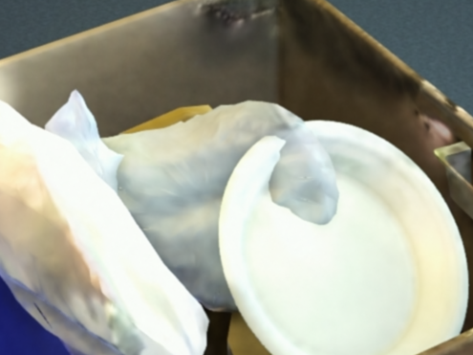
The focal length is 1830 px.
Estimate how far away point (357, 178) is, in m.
1.106
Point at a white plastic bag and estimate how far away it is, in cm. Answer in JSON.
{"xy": [103, 288], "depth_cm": 93.7}
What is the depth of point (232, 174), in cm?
104.4
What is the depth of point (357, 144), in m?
1.098
